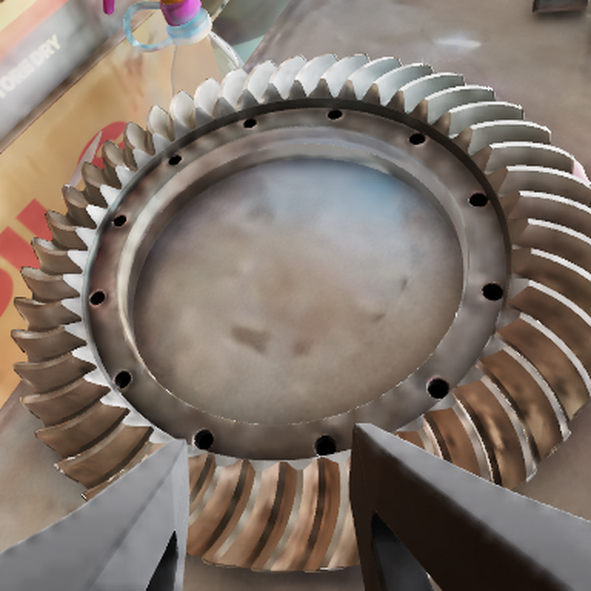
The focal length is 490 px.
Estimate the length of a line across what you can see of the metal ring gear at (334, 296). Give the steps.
Real size: about 26.4 cm
Endpoints: (36, 437), (583, 180)
Size in the image = sqrt((583 - 36)^2 + (437 - 180)^2) = 604 px
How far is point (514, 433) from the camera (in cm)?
17.1
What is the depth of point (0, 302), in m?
0.490
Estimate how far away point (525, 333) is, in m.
0.188
